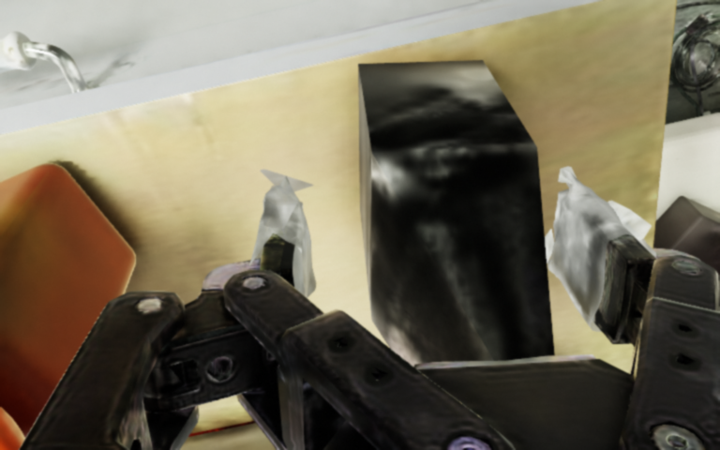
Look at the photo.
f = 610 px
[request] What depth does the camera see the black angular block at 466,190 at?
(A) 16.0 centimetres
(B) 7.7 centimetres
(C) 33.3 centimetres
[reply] A
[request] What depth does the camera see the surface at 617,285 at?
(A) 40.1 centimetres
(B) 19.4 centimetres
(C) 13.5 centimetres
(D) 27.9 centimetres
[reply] C
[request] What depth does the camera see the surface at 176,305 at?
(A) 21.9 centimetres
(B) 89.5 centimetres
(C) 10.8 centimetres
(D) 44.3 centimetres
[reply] C
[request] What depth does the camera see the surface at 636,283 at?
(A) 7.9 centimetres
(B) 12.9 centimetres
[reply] B
